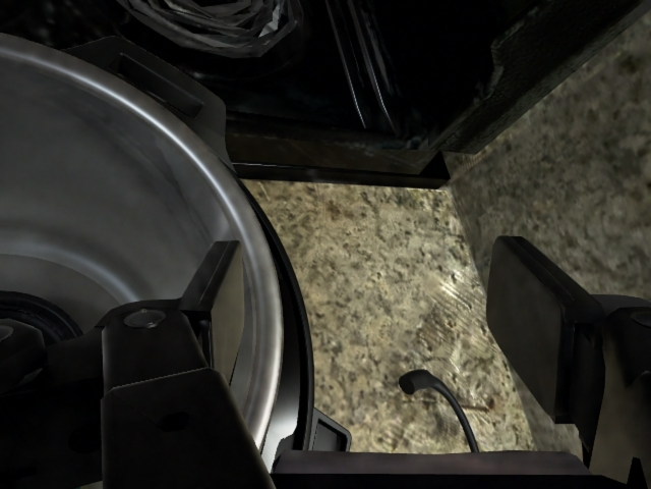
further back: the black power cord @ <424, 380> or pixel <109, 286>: The black power cord @ <424, 380>.
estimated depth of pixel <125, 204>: 233 mm.
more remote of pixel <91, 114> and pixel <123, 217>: Pixel <123, 217>.
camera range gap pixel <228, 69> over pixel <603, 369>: 392 mm.
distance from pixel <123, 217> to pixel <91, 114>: 66 mm.
